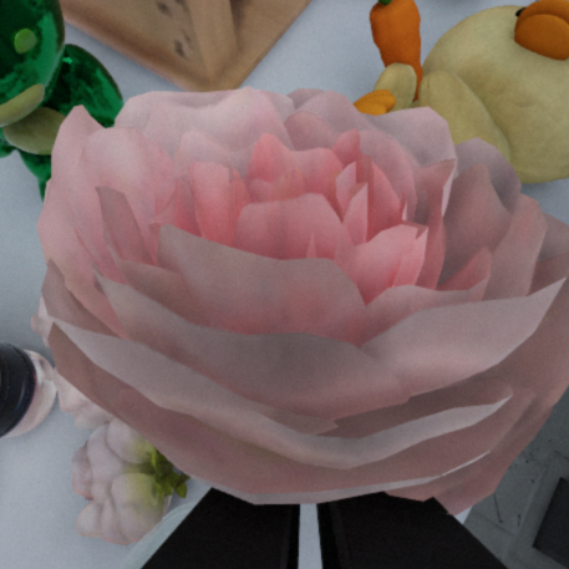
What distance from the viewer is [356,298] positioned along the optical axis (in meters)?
0.050

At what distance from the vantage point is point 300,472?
0.064m

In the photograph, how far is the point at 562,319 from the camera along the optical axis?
0.064 m

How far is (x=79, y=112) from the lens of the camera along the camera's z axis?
0.066 metres

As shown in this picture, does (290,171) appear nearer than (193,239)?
No

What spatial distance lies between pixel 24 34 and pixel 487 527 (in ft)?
2.856

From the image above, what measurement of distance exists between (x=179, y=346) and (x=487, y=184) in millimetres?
56

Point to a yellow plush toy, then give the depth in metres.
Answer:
(522, 105), 0.298 metres

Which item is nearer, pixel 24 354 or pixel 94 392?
pixel 94 392

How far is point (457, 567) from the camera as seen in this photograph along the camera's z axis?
4.8 centimetres

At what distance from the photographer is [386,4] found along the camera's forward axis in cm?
29.8

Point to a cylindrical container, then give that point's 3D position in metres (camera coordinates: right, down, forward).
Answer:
(10, 377), at (-0.188, 0.064, 0.292)

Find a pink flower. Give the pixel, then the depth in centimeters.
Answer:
(335, 336), 5.6 centimeters

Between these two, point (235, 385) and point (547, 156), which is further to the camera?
point (547, 156)

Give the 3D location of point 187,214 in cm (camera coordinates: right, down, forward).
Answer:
(-1.8, -1.3, 7.8)

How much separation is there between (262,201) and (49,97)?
282 mm

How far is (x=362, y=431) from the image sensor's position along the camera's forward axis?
6.8 cm

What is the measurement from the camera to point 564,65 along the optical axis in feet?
0.948

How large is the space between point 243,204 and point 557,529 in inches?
32.96

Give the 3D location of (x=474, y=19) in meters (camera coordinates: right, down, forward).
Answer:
(0.145, -0.202, 0.325)
